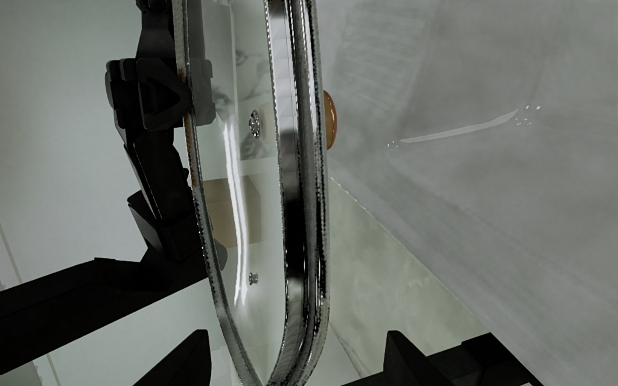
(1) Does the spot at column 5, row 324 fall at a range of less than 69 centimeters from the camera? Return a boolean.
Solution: true
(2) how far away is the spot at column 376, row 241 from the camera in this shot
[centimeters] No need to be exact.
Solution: I'd say 204 centimeters.
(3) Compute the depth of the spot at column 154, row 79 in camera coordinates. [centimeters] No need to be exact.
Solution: Close to 38 centimeters.
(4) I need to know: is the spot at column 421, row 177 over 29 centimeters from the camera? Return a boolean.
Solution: true
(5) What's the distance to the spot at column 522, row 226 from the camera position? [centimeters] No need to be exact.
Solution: Its depth is about 30 centimeters.
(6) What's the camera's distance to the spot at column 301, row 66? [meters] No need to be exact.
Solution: Roughly 0.10 meters from the viewpoint.
